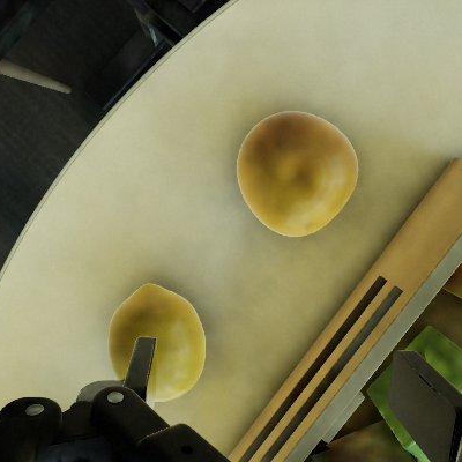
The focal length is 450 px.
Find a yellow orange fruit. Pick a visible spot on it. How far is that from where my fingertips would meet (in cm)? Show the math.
Where the fingertips would meet: pixel (273, 358), depth ≈ 16.8 cm
Yellow orange fruit: pixel (302, 153), depth ≈ 20.6 cm
Forward = object depth - fingertip depth = 20.6 - 16.8 = 3.8 cm
Right of the fingertips ≈ 2.1 cm
Down from the fingertips ≈ -8.3 cm
Total distance = sqrt(forward^2 + right^2 + down^2) = sqrt(3.8^2 + 2.1^2 + (-8.3)^2) = 9.4 cm
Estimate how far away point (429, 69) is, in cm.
24.7
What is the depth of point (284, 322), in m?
0.275
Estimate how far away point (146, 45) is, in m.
1.167
